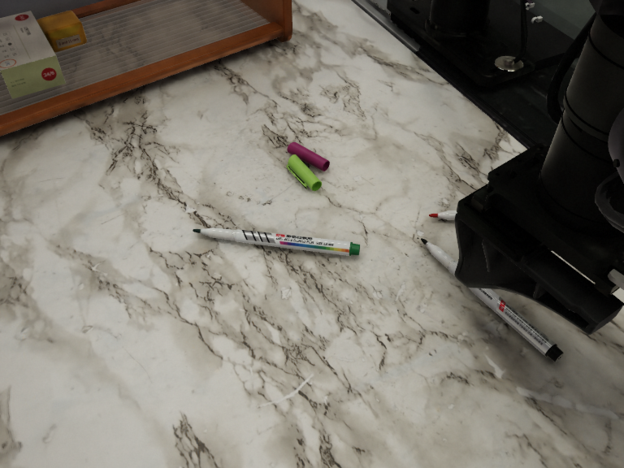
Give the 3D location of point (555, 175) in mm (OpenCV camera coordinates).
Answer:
(124, -30, 311)

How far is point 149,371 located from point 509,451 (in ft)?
0.783

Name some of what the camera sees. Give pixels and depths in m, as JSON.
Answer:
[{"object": "small box", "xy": [41, 67], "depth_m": 0.600}, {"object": "white pen", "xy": [528, 331], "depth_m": 0.421}, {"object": "magenta pen cap", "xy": [316, 161], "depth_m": 0.549}]

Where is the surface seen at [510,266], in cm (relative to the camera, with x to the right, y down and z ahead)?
(11.9, 1.9, 36.6)

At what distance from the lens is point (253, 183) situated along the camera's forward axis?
544 mm

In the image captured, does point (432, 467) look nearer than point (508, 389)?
Yes

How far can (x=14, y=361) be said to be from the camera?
16.57 inches

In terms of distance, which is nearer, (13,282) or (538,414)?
(538,414)

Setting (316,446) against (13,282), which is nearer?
(316,446)

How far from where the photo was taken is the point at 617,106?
0.264m

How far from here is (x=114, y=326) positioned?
440 millimetres

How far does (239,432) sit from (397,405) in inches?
4.06

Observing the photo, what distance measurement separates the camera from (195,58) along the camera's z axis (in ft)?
2.122

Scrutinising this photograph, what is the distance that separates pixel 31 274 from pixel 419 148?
0.354 meters

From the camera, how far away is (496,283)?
0.384 meters

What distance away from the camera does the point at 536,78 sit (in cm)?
65.1

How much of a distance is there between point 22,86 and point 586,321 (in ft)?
1.807

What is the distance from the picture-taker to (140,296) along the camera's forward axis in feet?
1.504
